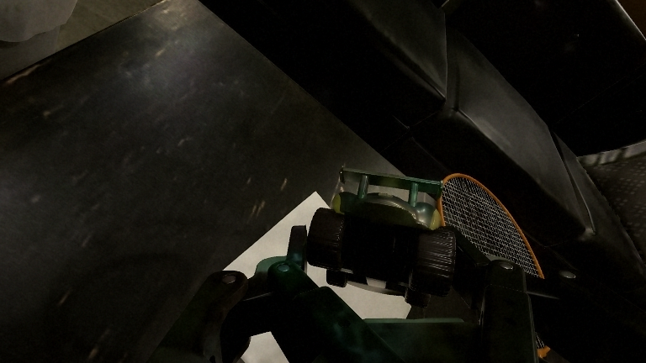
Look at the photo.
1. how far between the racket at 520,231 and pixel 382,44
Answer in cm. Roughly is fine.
Approx. 48 cm.
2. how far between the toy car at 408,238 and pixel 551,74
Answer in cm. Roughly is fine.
Approx. 134 cm.
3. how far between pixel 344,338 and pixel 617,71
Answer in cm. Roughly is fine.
Approx. 152 cm.
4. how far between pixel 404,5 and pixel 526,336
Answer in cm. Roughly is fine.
Approx. 95 cm.
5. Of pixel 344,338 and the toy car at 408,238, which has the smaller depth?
Pixel 344,338.
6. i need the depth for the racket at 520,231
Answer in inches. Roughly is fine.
Approx. 25 in.
